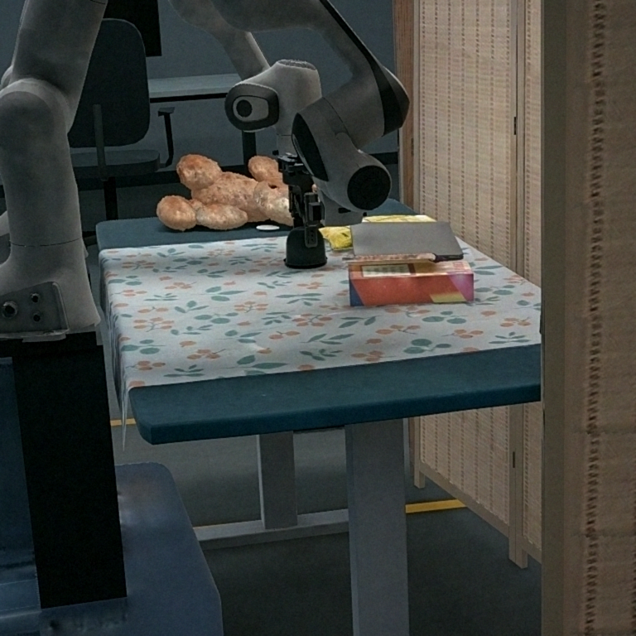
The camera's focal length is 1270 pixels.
Q: the depth at the brown teddy bear at column 208, row 187 (centimeters)? Answer in a sentence.
A: In camera coordinates, the brown teddy bear at column 208, row 187 has a depth of 284 cm.
Q: Which is nearer in depth, the surface at column 586, row 590 or the brown spiral notebook at column 418, row 259? Answer in a sentence.
A: Between the brown spiral notebook at column 418, row 259 and the surface at column 586, row 590, the nearer to the camera turns out to be the surface at column 586, row 590.
Q: Let me check the distance from the brown spiral notebook at column 418, row 259 to the brown teddy bear at column 208, row 187. Report lengths in centimeters. Answer in a sentence.
A: Measured in 3D, the distance from the brown spiral notebook at column 418, row 259 to the brown teddy bear at column 208, row 187 is 84 cm.
Q: depth from camera for the surface at column 401, row 28
Report lengths in centimeters. Answer in a sentence.
A: The estimated depth of the surface at column 401, row 28 from the camera is 299 cm.
